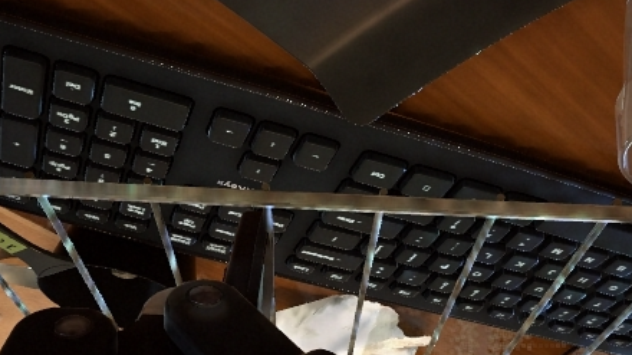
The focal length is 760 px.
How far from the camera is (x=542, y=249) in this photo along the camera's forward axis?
37.4 centimetres

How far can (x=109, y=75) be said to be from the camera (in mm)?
295

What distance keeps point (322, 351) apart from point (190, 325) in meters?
0.021

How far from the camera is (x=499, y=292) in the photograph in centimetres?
41.3

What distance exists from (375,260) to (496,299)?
0.254ft

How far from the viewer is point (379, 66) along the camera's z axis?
0.888 ft

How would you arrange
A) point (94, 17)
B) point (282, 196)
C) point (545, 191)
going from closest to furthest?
point (282, 196), point (94, 17), point (545, 191)

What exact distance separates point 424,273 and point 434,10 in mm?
180

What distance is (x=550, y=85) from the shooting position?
0.977ft

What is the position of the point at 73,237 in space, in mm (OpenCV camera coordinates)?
(-128, 32, 405)

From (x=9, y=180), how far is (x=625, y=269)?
0.333 metres

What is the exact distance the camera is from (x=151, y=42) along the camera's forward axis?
0.293m

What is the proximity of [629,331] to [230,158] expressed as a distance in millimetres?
268

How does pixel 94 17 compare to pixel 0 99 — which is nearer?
pixel 94 17

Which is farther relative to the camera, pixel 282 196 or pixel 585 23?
pixel 585 23

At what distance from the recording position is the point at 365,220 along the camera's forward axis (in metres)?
0.361

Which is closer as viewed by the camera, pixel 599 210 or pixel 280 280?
pixel 599 210

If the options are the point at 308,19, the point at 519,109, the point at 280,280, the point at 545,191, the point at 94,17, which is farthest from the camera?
the point at 280,280

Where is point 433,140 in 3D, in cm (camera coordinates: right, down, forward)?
(4.9, -1.6, 31.6)

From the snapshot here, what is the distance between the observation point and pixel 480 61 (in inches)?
11.40

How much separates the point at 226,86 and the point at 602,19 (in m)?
0.141

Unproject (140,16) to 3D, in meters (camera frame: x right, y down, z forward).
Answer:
(-0.067, -0.061, 0.287)

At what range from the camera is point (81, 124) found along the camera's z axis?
12.45 inches
